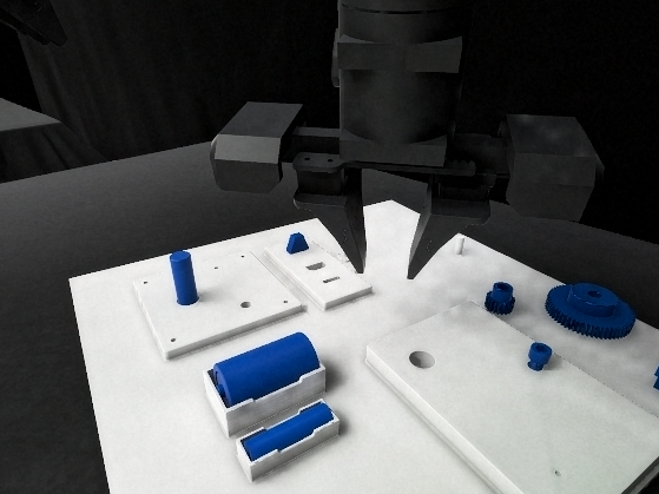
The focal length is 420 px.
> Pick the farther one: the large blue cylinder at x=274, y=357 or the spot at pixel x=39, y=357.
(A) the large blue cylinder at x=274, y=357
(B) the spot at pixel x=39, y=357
(B)
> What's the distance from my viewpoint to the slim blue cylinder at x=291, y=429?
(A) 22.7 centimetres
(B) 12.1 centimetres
(A)
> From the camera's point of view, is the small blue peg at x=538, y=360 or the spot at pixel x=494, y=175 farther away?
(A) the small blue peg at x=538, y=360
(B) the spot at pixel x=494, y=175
(A)
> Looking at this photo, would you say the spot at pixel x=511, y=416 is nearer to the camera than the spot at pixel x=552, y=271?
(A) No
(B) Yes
(B)
